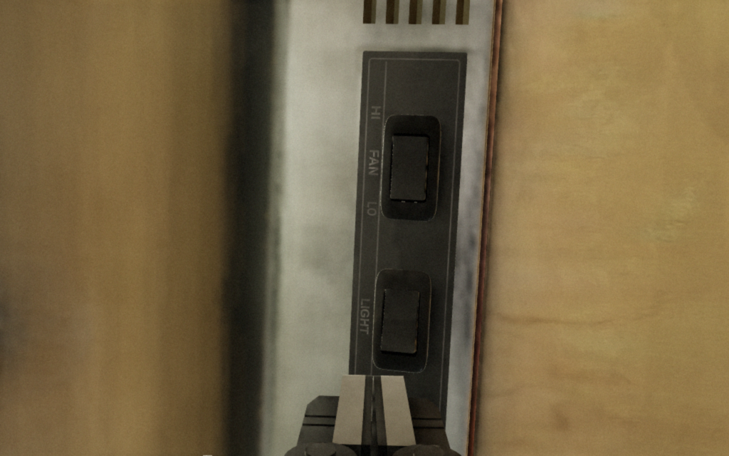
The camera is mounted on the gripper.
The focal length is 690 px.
For the fingers to point straight at the range hood light switch near [396, 304], how much horizontal and vertical travel is needed?
Right 7mm; up 13mm.
How far into the scene is the range hood light switch near [396, 304], counting from the camera?
202mm.
In this image, how far are the gripper's fingertips from the hood fan switch near [415, 162]?
79mm.
Determine the vertical component, in the gripper camera image, of the point at [360, 241]'s offset from the gripper's pointing line.
Up 31mm.
How deep is the point at [360, 241] relative to the fingertips, in the gripper's pointing direction?
61mm.
